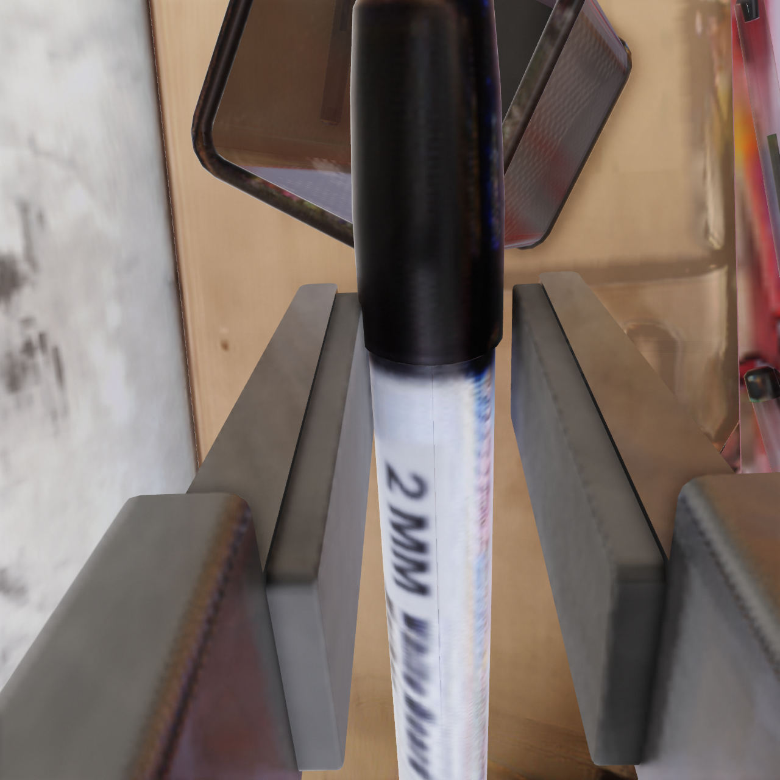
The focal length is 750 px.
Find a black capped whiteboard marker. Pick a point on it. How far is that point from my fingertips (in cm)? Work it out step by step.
Where the fingertips would meet: pixel (439, 355), depth: about 8.9 cm
Black capped whiteboard marker: pixel (428, 467), depth: about 8.6 cm
Forward = object depth - fingertip depth = 8.6 - 8.9 = -0.3 cm
Right of the fingertips: about -0.1 cm
Down from the fingertips: about 1.3 cm
Total distance = sqrt(forward^2 + right^2 + down^2) = sqrt((-0.3)^2 + (-0.1)^2 + 1.3^2) = 1.3 cm
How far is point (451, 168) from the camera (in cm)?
6.9
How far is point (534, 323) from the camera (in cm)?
7.4
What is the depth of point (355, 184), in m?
0.075
